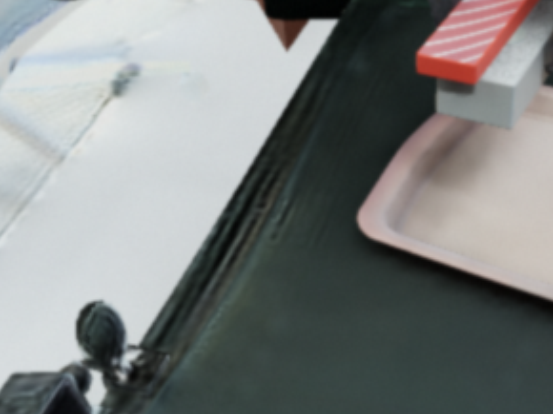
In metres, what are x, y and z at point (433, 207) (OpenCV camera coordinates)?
(0.079, 0.000, 0.531)

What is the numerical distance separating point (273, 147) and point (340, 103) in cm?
5.2

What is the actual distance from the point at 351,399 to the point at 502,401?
0.203 ft

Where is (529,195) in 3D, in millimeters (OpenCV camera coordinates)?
(126, -5, 530)

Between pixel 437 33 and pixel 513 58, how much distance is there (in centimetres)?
3.3

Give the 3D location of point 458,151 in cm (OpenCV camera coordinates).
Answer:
(9.6, -2.9, 56.3)

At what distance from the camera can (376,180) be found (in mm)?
556

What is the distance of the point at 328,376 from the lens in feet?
1.494

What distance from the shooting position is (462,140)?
57.0 centimetres

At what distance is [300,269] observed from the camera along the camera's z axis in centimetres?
51.0

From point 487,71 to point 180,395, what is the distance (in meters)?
0.189

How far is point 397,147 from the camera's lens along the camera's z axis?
1.888 ft

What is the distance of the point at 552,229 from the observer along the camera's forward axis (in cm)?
50.9

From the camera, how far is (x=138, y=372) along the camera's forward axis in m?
0.464

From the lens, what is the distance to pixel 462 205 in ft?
1.738

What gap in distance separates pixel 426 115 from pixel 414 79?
0.124 ft

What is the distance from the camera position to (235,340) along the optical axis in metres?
0.478
